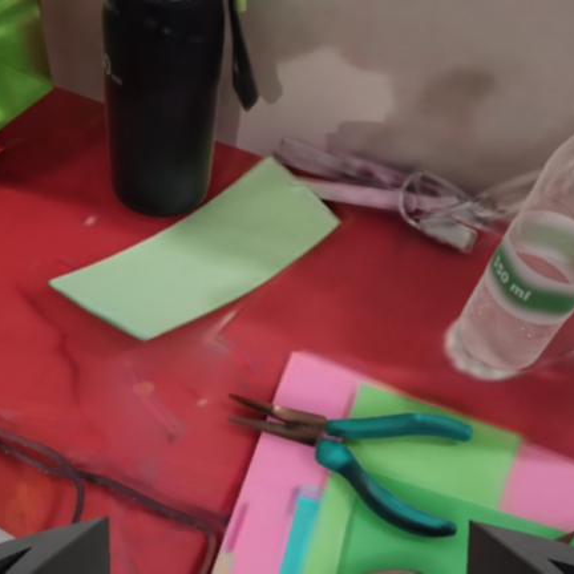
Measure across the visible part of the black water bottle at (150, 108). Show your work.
Actual size ≈ 7.8 cm
Edge pixels: (105, 108), (217, 108)
Size in the image = 217 − 105 = 112 px
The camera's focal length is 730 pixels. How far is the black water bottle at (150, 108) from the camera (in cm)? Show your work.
Distance from the camera = focal length × actual size / size in the image = 730 × 7.8 / 112 = 50.8 cm
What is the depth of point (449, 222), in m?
0.595
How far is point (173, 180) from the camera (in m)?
0.538
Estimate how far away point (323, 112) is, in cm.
57.5
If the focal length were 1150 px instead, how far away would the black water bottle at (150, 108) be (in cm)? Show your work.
Distance from the camera = focal length × actual size / size in the image = 1150 × 7.8 / 112 = 80.1 cm
